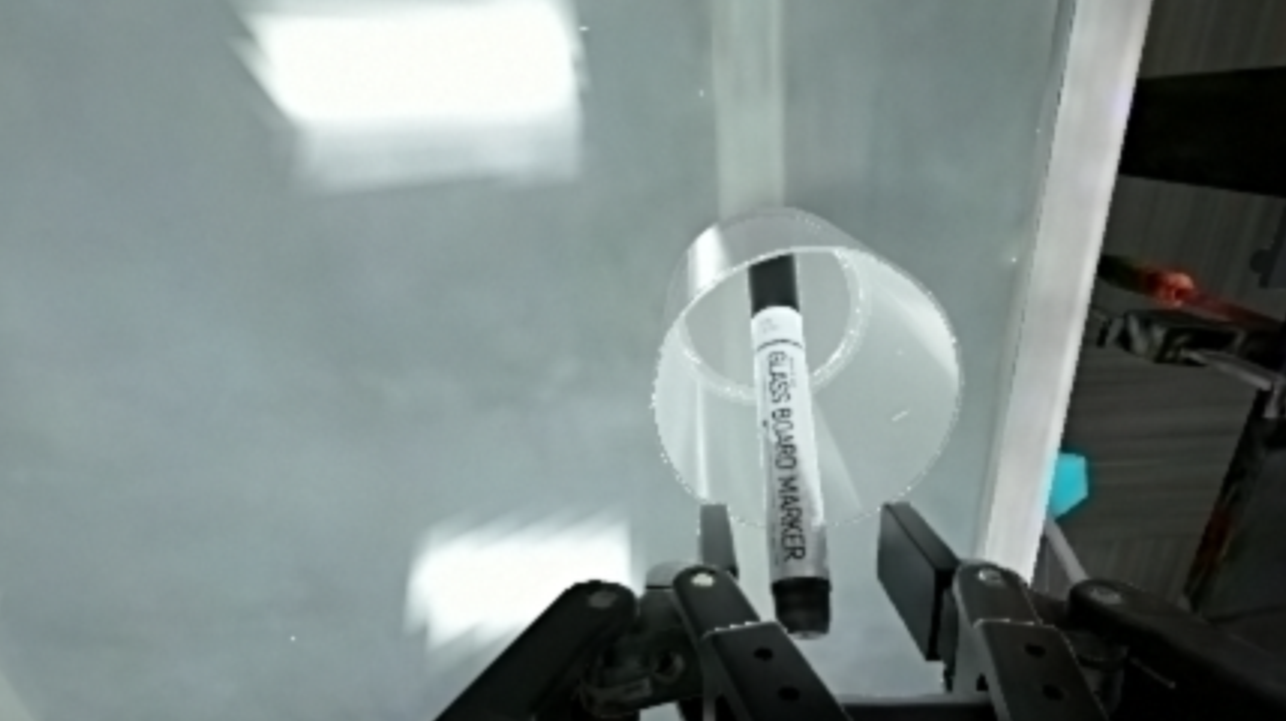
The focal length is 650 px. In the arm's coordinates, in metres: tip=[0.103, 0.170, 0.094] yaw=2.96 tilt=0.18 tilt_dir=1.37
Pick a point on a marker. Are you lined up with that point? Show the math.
Marker: at (779, 377)
Spot straight below the gripper: (788, 488)
Offset right in the picture ≈ -0.002 m
Offset up in the picture ≈ 0.030 m
Picture right, in the arm's axes = (cos(yaw), sin(yaw)) = (cos(2.96), sin(2.96)) = (-0.984, 0.181)
Picture up, in the arm's axes = (-sin(yaw), cos(yaw)) = (-0.181, -0.984)
Move = offset right × picture right + offset up × picture up = -0.002 × (-0.984, 0.181) + 0.030 × (-0.181, -0.984) = (-0.003, -0.030) m
Goal = tip + move = (0.103, 0.170) + (-0.003, -0.030) = (0.100, 0.140) m
Length of the move = √((-0.003)² + (-0.030)²) = 0.030 m
Lined up (within 0.02 m)? 0.030 ≥ 0.02, so no
